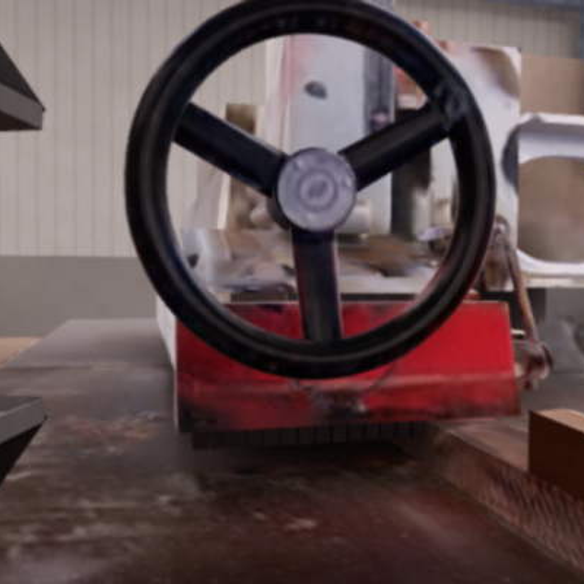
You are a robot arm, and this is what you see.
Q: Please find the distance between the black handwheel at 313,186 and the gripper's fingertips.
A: About 23.0 centimetres
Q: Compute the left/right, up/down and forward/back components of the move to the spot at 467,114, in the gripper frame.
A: 16.0 centimetres right, 9.3 centimetres up, 22.6 centimetres forward
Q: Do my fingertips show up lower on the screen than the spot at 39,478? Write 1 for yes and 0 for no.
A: 0
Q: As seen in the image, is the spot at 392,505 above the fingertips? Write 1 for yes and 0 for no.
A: 0
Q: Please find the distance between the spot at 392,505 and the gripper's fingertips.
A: About 28.0 centimetres
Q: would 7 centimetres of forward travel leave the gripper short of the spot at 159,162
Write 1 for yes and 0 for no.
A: 1
